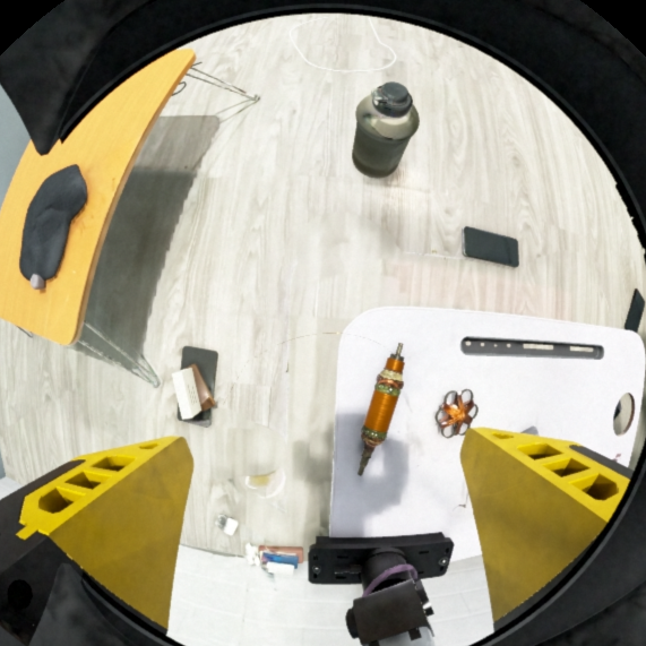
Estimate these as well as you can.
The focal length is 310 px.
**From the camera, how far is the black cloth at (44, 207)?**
That's 34.5 centimeters.

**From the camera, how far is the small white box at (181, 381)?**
That's 51.8 centimeters.

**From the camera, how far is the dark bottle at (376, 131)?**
That's 44.4 centimeters.

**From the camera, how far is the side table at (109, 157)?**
That's 37.7 centimeters.

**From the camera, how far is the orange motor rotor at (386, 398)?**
That's 31.7 centimeters.

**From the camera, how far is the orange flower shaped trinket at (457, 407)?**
That's 32.7 centimeters.

